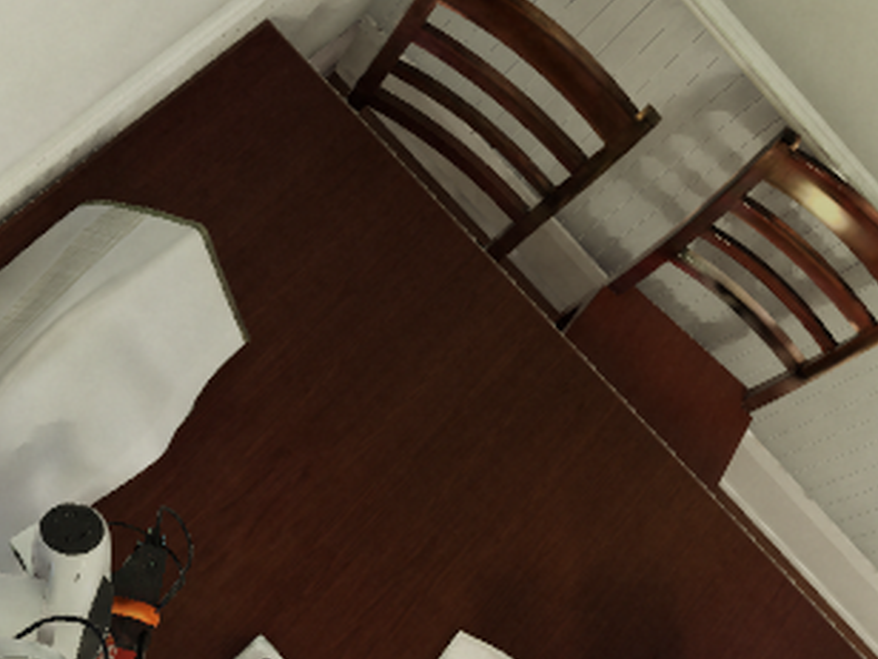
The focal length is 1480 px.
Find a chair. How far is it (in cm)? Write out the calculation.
Position in the image: (688, 403)
Opposite edges: (682, 220), (813, 379)
Size in pixels = sqrt((813 - 682)^2 + (379 - 220)^2) = 206 px
Actual size ≈ 40.6 cm
Depth = focal length * actual size / size in pixels = 1480 * 40.6 / 206 = 291.7 cm
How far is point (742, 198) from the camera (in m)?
2.589
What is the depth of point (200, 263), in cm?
200.0
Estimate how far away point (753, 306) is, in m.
2.798
